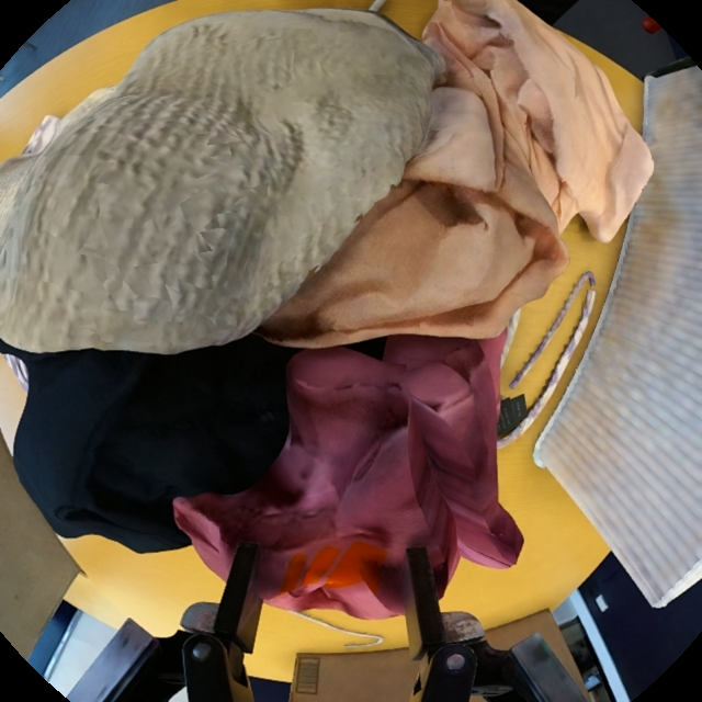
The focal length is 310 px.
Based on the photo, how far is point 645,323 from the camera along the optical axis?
0.435 feet

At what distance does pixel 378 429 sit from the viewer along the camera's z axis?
9.8 centimetres

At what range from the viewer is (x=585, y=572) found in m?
0.300

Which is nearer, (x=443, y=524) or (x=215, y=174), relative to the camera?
(x=215, y=174)

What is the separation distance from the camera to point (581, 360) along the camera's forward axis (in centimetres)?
18.1

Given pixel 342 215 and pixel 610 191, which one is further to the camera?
pixel 610 191

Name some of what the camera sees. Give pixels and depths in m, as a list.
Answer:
- light grey cloth [222,109]: 0.057 m
- peach cloth [505,169]: 0.080 m

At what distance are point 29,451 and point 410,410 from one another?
0.171 m

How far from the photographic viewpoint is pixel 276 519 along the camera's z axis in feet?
0.315

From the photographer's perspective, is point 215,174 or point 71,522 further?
point 71,522

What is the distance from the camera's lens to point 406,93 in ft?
0.262

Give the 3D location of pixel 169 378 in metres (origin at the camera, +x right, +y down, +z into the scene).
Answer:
(-0.074, 0.011, 0.111)

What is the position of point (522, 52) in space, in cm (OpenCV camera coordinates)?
(8.2, -14.3, 8.1)

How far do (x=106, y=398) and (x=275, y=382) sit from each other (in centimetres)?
7.7

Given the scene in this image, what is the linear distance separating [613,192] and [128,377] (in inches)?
10.11

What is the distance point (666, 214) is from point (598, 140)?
80mm

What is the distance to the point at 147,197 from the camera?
43 mm

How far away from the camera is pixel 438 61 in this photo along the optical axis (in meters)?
0.090
